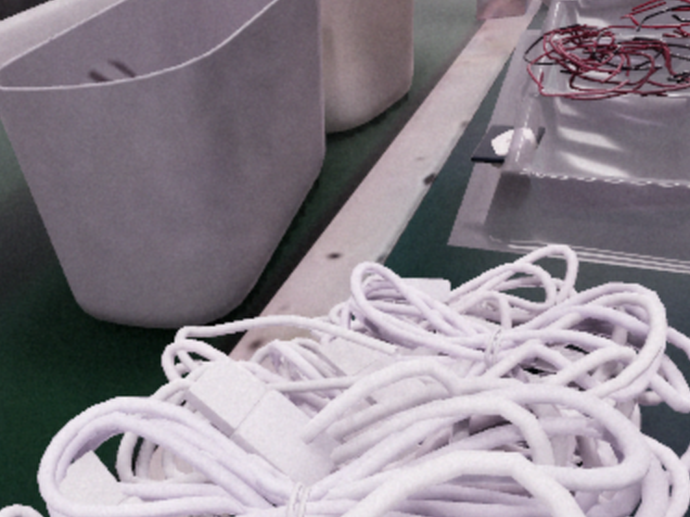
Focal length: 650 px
Measure the straight-line distance from the surface at column 345, row 238 to the open-topped container at column 227, row 113. (Unit: millimetres) Return JSON.
Answer: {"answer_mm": 108}
The open-topped container at column 227, row 113 is how far from the camera in millimetres? Return JSON.
Answer: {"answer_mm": 250}
What's the camera's distance to the surface at column 457, row 50 in millimetres? Return JSON.
Answer: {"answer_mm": 589}
How far from the camera would you say the surface at column 408, row 50 is in millimetres? Return JSON.
Answer: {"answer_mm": 488}
How far away from the viewer does the surface at column 375, row 223 sit in millimetres? Return JSON.
Answer: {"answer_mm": 348}
What's the camera's distance to the surface at column 520, row 358 in millimetres? Return JSON.
Answer: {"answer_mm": 178}
Tell me the distance from the camera to the surface at column 444, row 6. (Unit: millimetres) Return JSON.
Answer: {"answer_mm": 720}
What depth does the camera see the surface at column 281, row 245 at in millimetres? Return JSON.
Answer: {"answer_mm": 341}
